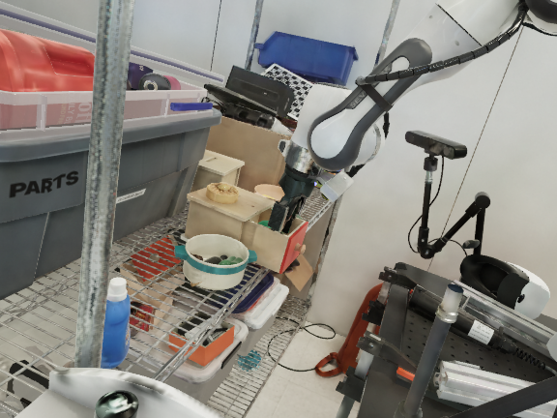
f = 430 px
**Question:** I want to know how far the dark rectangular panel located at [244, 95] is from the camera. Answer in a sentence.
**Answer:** The camera sees the dark rectangular panel located at [244, 95] at a depth of 139.6 centimetres.

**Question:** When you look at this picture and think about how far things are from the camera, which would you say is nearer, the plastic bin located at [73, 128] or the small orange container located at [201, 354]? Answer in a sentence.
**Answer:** Of the two, the plastic bin located at [73, 128] and the small orange container located at [201, 354], the one nearest the camera is the plastic bin.

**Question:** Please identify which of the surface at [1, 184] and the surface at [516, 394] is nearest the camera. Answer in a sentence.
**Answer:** Of the surface at [1, 184] and the surface at [516, 394], the shallower in depth is the surface at [516, 394].

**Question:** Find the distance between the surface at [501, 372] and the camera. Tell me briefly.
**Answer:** The camera depth at the surface at [501, 372] is 70.3 centimetres.

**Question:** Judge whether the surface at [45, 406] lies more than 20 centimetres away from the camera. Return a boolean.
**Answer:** true

